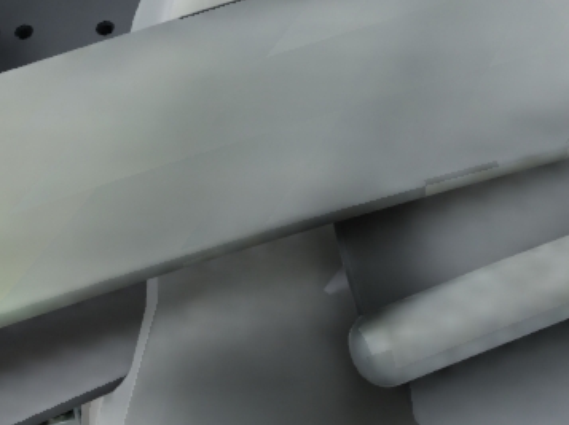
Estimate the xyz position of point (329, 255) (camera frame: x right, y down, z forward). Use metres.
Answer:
(0.006, 0.006, 0.126)

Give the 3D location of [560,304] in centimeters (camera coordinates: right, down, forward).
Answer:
(3.3, 1.1, 11.7)

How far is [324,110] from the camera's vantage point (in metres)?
0.12

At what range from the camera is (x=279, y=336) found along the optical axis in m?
0.12

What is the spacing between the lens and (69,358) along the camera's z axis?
0.12m

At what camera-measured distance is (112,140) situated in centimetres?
11.8

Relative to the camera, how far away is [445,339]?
0.370 feet

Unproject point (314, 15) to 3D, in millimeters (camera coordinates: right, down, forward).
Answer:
(4, -27, 133)

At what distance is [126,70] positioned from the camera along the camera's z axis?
125 millimetres

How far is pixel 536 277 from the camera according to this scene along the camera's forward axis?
0.381 ft

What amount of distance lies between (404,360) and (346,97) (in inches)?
1.36

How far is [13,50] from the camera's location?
0.997 ft

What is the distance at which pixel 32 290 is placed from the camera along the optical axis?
10.5 centimetres

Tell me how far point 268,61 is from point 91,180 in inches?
1.13
